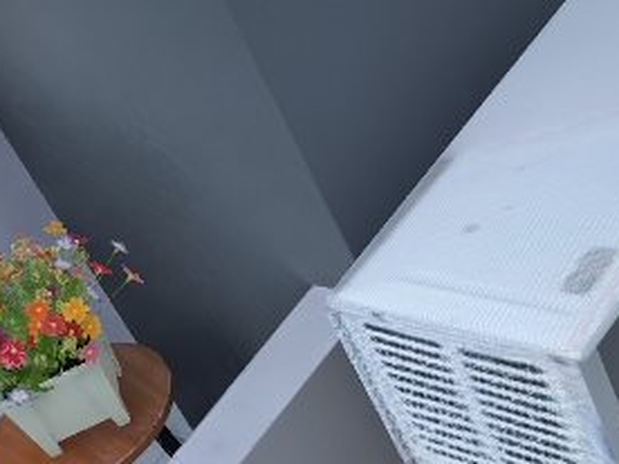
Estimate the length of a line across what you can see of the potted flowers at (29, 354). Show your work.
True span ~ 30.0 cm
Edges: (15, 240), (41, 448)
Span in the image = sqrt((41 - 15)**2 + (448 - 240)**2) = 210 px
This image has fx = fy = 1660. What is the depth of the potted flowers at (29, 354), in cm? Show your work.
Distance = focal length * true span / span in the image = 1660 * 30.0 / 210 = 237.1 cm
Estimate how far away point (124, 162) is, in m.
2.267
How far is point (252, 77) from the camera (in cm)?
191.9
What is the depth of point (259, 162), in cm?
204.9
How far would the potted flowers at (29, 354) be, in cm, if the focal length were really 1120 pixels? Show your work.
Distance = focal length * true span / span in the image = 1120 * 30.0 / 210 = 160.0 cm
